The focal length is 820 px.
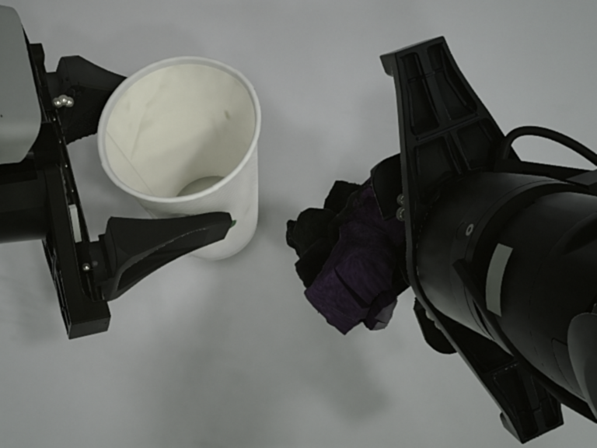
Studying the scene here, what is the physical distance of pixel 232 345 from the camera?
0.485 m

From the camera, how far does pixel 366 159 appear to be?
1.735 feet

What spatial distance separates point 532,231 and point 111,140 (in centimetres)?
25.1

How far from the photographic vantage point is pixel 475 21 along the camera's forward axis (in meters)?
0.566

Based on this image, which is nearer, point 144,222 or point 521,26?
point 144,222

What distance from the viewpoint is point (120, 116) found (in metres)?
0.428

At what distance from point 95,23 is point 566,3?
331 mm

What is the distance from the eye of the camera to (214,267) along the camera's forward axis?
0.505 meters

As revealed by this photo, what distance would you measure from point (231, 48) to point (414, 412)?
275mm

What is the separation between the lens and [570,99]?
0.538 meters

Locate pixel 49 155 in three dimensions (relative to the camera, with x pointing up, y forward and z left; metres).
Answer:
(0.031, 0.377, 0.115)

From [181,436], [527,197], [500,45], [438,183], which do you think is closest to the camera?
[527,197]

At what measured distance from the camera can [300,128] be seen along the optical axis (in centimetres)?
54.0

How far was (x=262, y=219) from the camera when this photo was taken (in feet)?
1.692

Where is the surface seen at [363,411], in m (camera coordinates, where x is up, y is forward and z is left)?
(-0.106, 0.466, -0.037)

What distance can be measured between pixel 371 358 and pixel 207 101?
6.90 inches

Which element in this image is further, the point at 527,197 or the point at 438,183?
the point at 438,183
